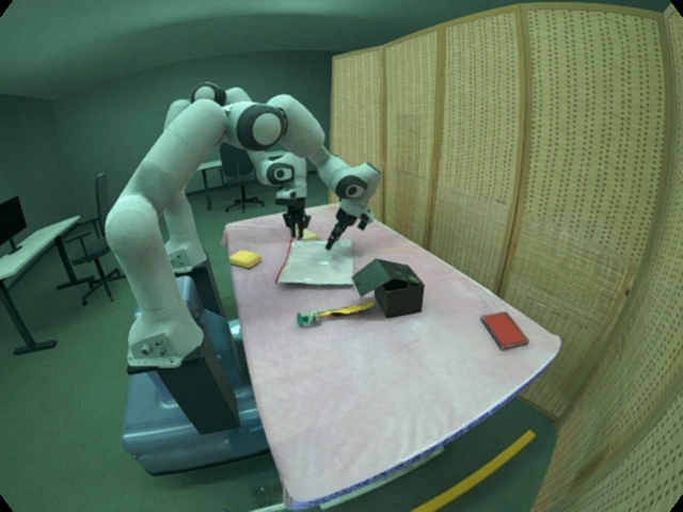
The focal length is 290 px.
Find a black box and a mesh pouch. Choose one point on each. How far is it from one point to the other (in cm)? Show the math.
Black box: pixel (391, 285), depth ≈ 80.8 cm
Mesh pouch: pixel (319, 264), depth ≈ 98.2 cm
Difference in the image plane ≈ 22.4 cm
Depth difference = 98.2 − 80.8 = 17.4 cm
Straight-line distance = √(difference in the image plane² + depth difference²) = √(22.4² + 17.4²) = 28.4 cm
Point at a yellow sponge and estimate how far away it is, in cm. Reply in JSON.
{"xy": [243, 260], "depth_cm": 98.1}
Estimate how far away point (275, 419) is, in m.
0.462
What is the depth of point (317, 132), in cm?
67.2
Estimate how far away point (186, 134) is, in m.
0.458
